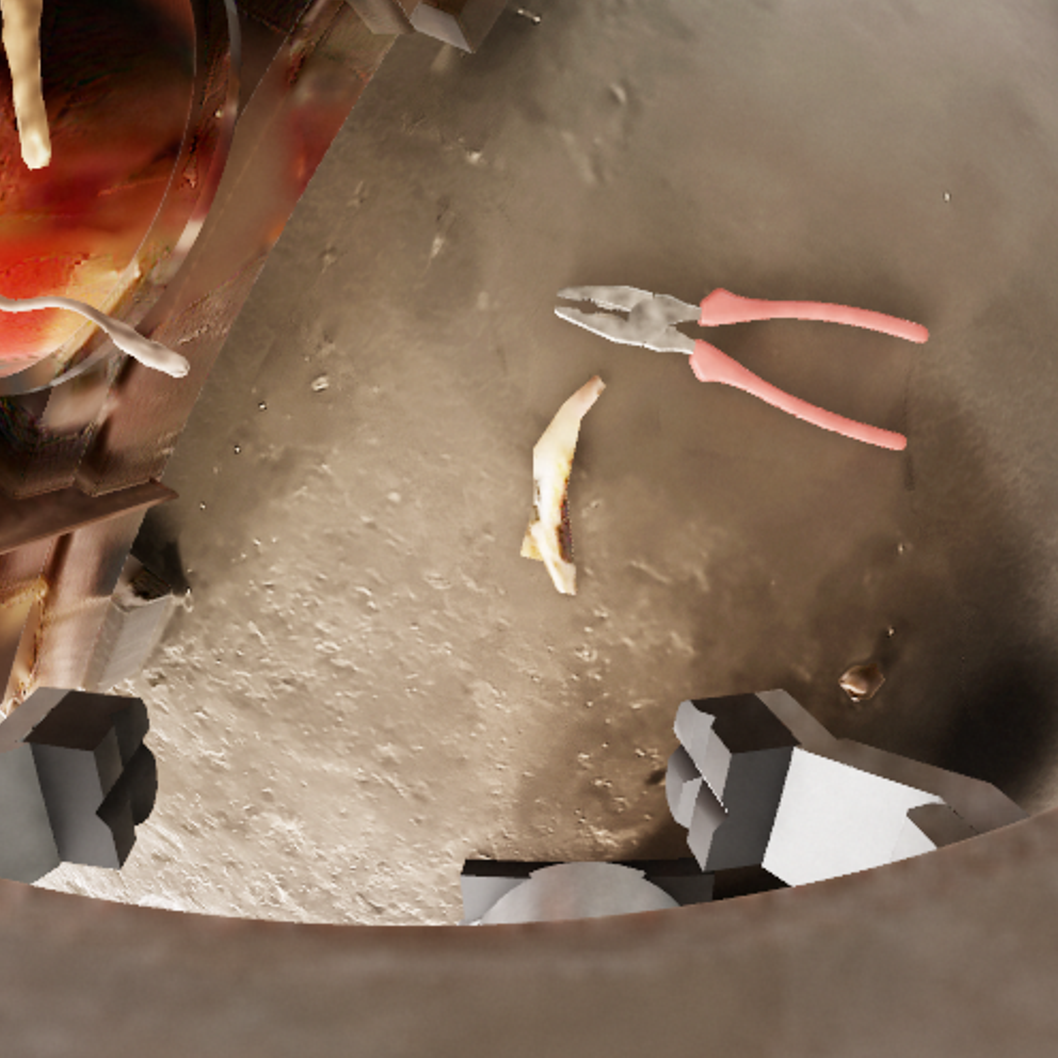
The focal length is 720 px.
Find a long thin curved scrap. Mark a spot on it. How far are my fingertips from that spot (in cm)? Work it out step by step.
Where the fingertips would meet: pixel (412, 750), depth ~ 9.0 cm
Long thin curved scrap: pixel (553, 517), depth ~ 39.7 cm
Ahead = object depth - fingertip depth = 39.7 - 9.0 = 30.7 cm
Right of the fingertips ~ 7.3 cm
Down from the fingertips ~ -1.2 cm
Straight-line distance = sqrt(ahead**2 + right**2 + down**2) = sqrt(30.7**2 + 7.3**2 + (-1.2)**2) = 31.6 cm
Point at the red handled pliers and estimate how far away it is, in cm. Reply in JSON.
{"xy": [643, 303], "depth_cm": 36.3}
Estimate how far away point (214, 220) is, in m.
0.300
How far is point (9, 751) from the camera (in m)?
0.066
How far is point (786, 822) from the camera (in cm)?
7.1
